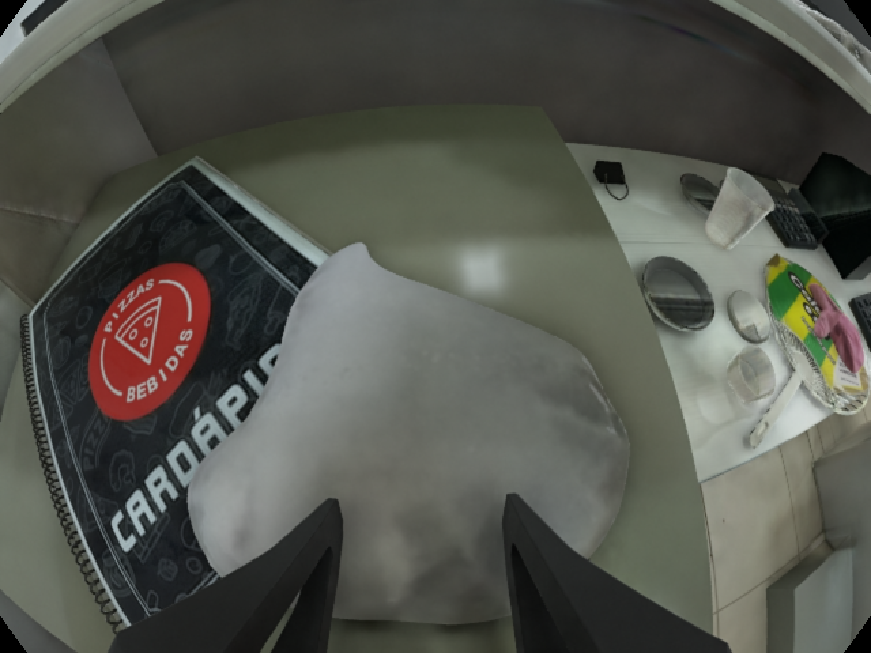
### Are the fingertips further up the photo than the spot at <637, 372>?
no

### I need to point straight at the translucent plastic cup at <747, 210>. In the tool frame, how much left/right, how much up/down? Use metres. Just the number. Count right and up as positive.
[+0.350, +0.114]

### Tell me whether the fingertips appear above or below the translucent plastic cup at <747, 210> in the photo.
below

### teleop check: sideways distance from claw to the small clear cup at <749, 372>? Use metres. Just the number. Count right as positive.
+0.317

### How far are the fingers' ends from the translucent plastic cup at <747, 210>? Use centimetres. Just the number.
43.4

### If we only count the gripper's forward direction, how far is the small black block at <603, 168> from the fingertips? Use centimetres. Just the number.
35.6

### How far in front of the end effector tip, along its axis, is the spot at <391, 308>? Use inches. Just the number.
2.4

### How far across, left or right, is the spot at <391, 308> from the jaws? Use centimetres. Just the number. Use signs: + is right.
-1.3

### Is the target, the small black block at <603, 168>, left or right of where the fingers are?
right

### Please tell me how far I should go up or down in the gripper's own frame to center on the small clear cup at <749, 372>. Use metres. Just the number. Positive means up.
-0.045

